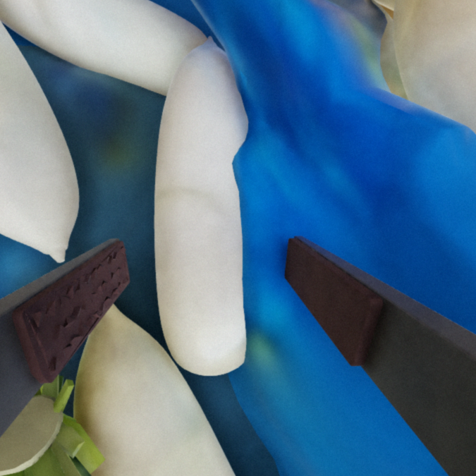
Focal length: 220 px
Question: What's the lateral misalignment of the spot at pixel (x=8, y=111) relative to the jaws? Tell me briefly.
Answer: Something like 94 mm left.

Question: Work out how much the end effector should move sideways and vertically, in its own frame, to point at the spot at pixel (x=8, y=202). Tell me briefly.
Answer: Move 94 mm left and 24 mm up.

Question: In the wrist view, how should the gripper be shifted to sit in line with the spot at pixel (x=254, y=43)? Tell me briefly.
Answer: Shift it 21 mm right and 87 mm up.

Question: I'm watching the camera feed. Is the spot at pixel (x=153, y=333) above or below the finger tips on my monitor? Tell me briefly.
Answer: In the 2D image, the spot at pixel (x=153, y=333) is below the finger tips.

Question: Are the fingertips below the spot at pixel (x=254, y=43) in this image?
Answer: Yes.

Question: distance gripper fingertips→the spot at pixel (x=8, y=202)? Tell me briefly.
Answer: Approximately 99 mm.

